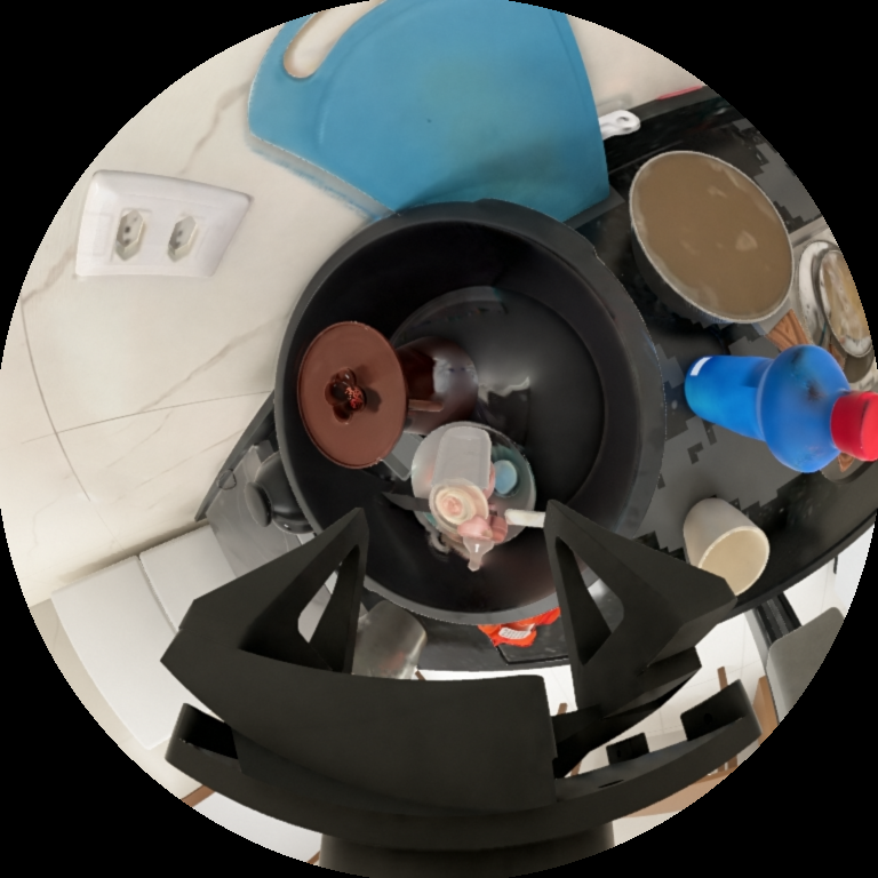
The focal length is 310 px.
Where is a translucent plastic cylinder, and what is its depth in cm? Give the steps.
Position in the image: (469, 462)
Endpoints: (460, 484), (464, 426)
Apparent size = sqrt((464 - 460)^2 + (484 - 426)^2) = 58 px
Physical size: about 6.3 cm
Depth = focal length * physical size / apparent size = 310 * 6.3 / 58 = 33.7 cm
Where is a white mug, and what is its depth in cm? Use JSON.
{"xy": [716, 550], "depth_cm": 24.0}
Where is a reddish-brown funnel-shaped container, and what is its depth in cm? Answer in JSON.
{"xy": [360, 425], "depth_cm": 26.1}
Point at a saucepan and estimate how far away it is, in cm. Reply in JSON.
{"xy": [678, 239], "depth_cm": 16.1}
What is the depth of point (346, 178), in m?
0.15
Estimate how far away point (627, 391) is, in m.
0.19
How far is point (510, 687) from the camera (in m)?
0.03
